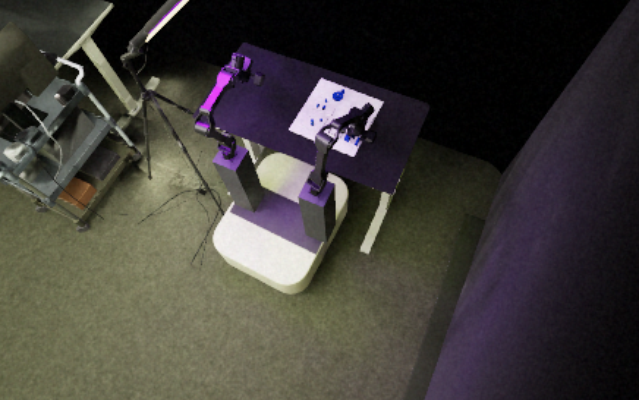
Relative to the camera, the cart at (49, 178) sits at a depth of 2.72 meters.
The straight-line distance between the point at (326, 197) and the point at (290, 78) is 0.77 meters.
In camera coordinates, the point at (290, 78) has a depth of 2.46 meters.
From where the picture was taken, the point at (167, 6) is about 1.67 meters away.
In this image, the depth of the point at (233, 115) is roughly 2.38 meters.
The distance between the lens and the point at (68, 176) is 2.69 meters.
